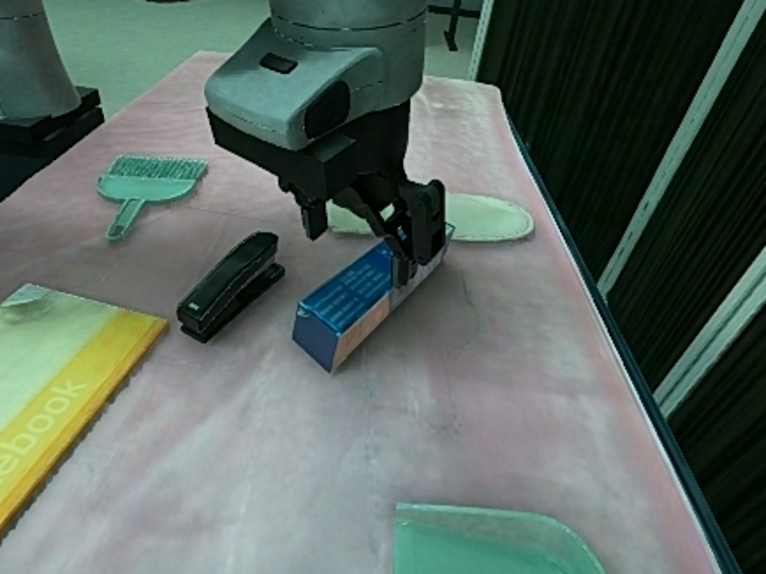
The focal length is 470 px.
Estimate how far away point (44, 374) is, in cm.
37.7
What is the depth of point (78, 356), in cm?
39.3
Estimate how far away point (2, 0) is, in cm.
62.3
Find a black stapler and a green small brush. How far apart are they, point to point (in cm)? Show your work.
Black stapler: at (219, 287), depth ≈ 42.6 cm
Green small brush: at (180, 171), depth ≈ 64.8 cm
Difference in the image plane ≈ 18.4 cm
Depth difference = 64.8 − 42.6 = 22.2 cm
Total distance = √(difference in the image plane² + depth difference²) = √(18.4² + 22.2²) = 28.8 cm
